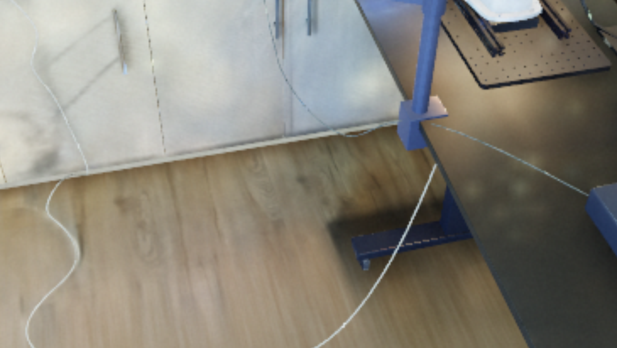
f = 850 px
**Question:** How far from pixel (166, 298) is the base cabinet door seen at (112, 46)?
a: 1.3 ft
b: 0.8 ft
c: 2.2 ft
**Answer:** c

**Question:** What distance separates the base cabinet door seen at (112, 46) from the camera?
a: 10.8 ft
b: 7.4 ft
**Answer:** b

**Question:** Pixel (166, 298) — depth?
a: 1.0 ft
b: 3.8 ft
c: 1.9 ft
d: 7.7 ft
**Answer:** d

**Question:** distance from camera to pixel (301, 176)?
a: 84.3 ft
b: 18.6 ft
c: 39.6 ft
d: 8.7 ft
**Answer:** d

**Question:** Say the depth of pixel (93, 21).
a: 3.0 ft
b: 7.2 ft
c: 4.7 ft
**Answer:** b

